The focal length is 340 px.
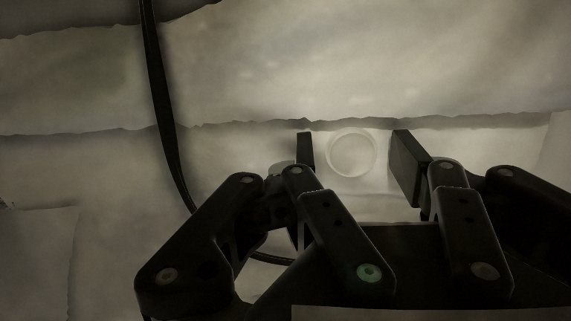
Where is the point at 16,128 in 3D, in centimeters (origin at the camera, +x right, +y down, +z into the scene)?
(-11.3, -1.3, 14.2)

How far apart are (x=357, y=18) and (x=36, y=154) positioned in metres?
0.163

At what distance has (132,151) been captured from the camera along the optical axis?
177mm

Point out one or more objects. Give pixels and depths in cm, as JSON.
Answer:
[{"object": "white bottle cap", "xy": [352, 156], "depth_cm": 17.3}, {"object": "kettle power cord", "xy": [162, 117], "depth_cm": 16.4}]

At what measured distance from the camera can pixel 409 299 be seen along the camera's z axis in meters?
0.076

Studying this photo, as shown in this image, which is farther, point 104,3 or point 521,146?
point 521,146

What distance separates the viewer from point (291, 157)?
0.589ft

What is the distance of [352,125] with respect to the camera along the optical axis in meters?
0.172

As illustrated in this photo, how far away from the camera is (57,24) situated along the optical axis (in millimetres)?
150

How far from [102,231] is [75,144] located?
0.170 ft

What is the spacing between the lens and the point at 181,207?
0.202 m

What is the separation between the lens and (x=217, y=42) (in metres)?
0.143

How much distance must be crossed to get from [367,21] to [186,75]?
0.263 ft

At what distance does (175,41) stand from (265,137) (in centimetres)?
6.1

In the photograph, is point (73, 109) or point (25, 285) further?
point (25, 285)

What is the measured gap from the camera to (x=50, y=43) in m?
0.136

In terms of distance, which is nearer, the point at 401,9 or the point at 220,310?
the point at 220,310

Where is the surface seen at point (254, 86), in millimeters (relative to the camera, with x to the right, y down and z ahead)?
(-14, -33, 151)
